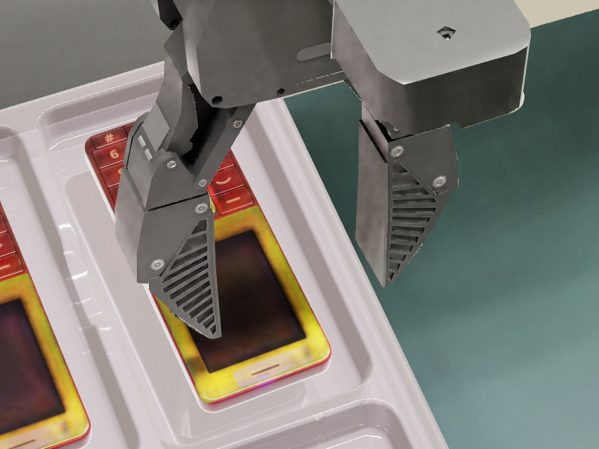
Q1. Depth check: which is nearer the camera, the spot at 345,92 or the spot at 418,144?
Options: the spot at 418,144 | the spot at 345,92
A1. the spot at 418,144

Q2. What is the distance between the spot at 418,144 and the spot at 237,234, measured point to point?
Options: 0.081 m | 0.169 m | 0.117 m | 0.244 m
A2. 0.117 m

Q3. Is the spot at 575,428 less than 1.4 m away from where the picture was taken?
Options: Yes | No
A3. Yes

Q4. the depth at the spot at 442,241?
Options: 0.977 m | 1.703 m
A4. 0.977 m

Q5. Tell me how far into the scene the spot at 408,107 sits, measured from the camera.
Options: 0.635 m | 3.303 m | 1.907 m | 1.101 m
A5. 0.635 m

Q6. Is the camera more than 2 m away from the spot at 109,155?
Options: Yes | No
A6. No

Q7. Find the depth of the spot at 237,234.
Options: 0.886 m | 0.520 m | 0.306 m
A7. 0.886 m

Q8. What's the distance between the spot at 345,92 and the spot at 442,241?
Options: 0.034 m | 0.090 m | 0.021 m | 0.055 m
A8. 0.090 m

